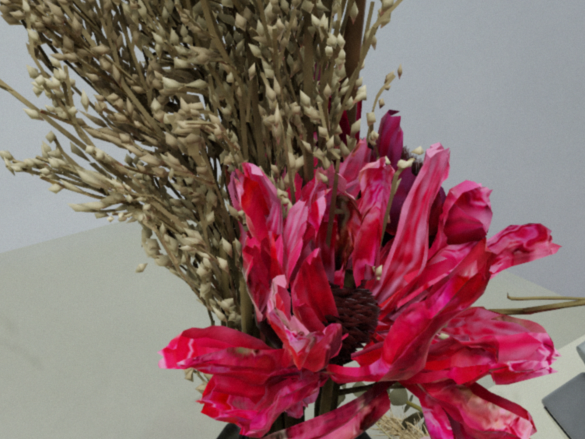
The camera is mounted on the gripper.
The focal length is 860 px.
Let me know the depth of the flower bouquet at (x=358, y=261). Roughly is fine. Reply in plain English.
Somewhere near 0.12 meters.
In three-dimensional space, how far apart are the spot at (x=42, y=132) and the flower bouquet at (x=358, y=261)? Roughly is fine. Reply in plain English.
About 0.68 meters, straight-line.
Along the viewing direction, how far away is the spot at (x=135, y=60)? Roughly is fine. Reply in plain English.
I'd estimate 0.11 meters.
